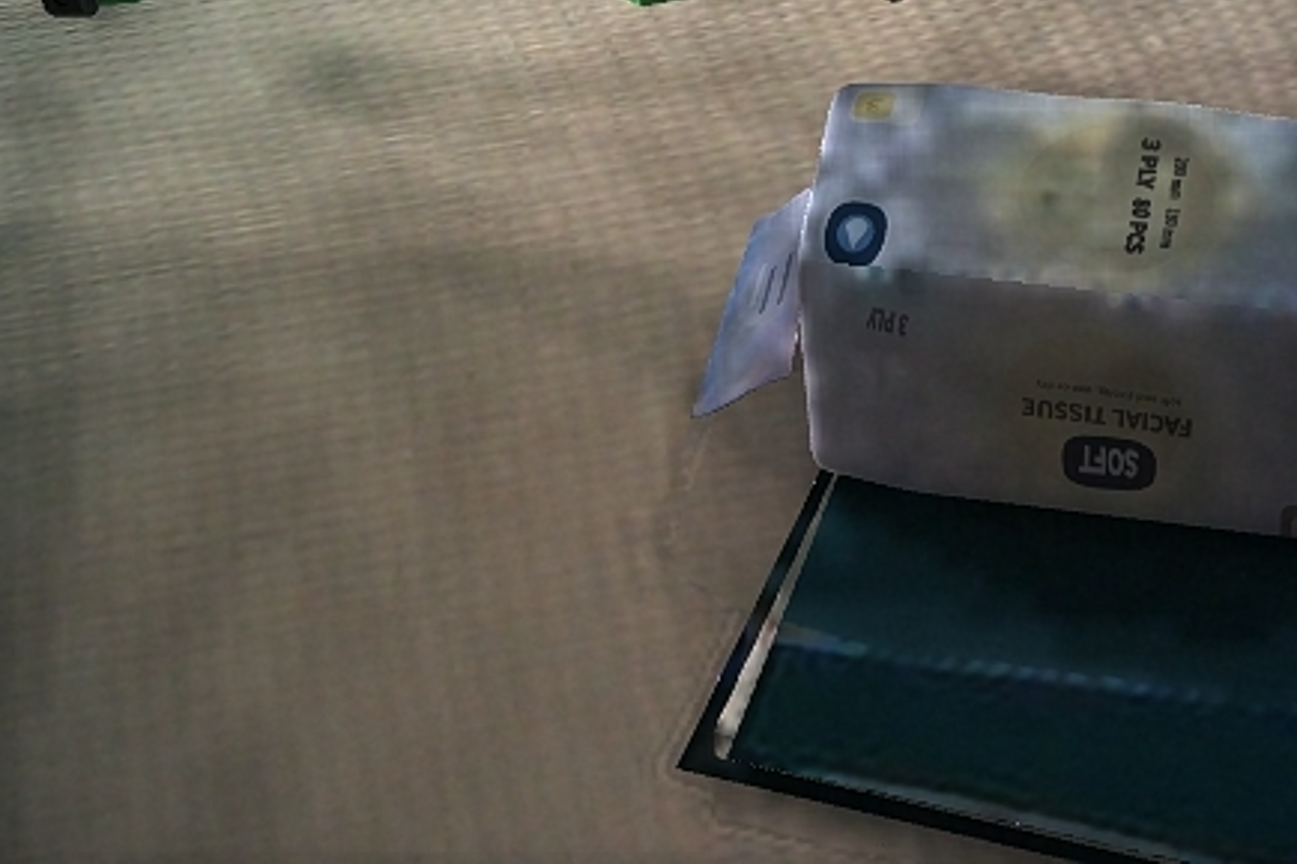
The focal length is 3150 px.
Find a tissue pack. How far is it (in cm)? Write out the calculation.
Location: (1023, 252)
Edges: (1058, 507), (1108, 98)
Apparent size = sqrt((1108 - 1058)^2 + (507 - 98)^2) = 412 px
Actual size: about 13.7 cm
Depth = focal length * actual size / apparent size = 3150 * 13.7 / 412 = 104.7 cm
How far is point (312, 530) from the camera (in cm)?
110.7
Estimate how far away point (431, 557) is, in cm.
109.4
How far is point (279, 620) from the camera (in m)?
1.080
